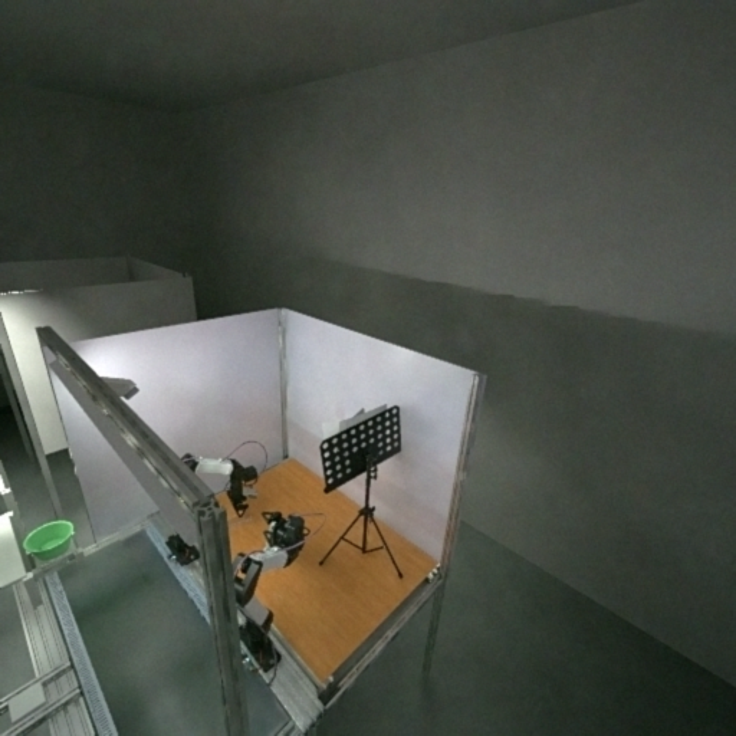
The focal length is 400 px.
Input: What's the distance from my viewpoint to the green basin at pixel <61, 531>? Measure in centimeters. Roughly is fine. Write numbers in words.
Output: One hundred seventy-six centimetres
Input: Is the gap between the camera and pixel <309, 446> smaller than 110 centimetres?
Output: No
Input: What's the distance from my viewpoint to pixel <268, 338>? Measure in centimeters. Roughly is fine. Write numbers in words.
Output: Two hundred seventeen centimetres
Input: What depth does the camera see the black music stand at pixel <361, 463> at? Measure in centimeters. Roughly is fine. Write numbers in words.
Output: One hundred sixty-five centimetres
Input: Does pixel <433, 321> fall at a range of less than 100 centimetres from the camera?
Output: No
Input: depth from camera for pixel <374, 457>
Measure in centimeters. Roughly is fine. Write numbers in words.
Output: One hundred sixty-two centimetres
